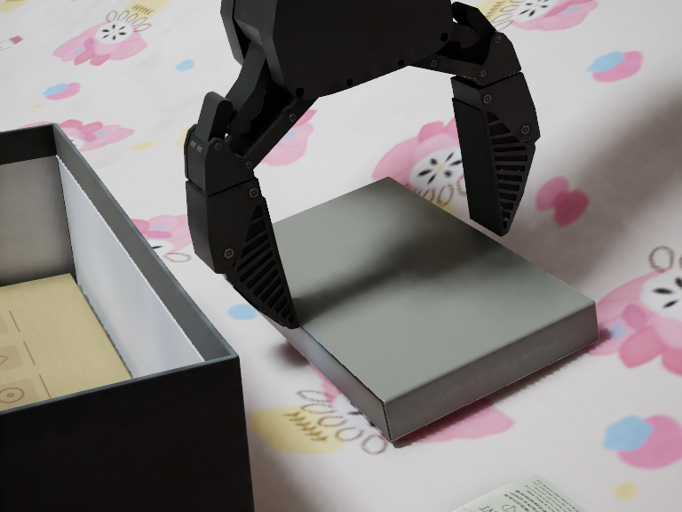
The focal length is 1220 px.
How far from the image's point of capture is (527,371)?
50.9cm

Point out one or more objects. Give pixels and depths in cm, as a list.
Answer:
- grey flat carton (451, 292): 54.2 cm

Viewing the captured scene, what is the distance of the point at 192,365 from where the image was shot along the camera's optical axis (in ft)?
1.166

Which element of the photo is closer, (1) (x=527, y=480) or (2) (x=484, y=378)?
(1) (x=527, y=480)

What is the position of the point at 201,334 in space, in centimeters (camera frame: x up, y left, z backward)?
(-2.5, 4.4, -38.8)

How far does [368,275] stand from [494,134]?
8.7 centimetres

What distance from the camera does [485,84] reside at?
1.785ft

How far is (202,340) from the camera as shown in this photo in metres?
0.387

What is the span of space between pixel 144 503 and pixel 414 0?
0.237 m

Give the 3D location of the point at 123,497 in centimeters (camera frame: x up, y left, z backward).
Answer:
(-7.1, 6.4, -36.0)

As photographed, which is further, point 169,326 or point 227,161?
point 227,161

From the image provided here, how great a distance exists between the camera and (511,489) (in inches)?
17.86

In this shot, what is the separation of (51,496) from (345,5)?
23.0cm

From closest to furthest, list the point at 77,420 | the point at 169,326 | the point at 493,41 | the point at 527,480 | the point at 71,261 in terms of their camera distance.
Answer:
the point at 77,420
the point at 169,326
the point at 527,480
the point at 493,41
the point at 71,261

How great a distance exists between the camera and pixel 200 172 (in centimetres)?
50.3

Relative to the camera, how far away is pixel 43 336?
533mm

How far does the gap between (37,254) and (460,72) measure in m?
0.215

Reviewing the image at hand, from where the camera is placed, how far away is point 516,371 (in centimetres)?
50.7
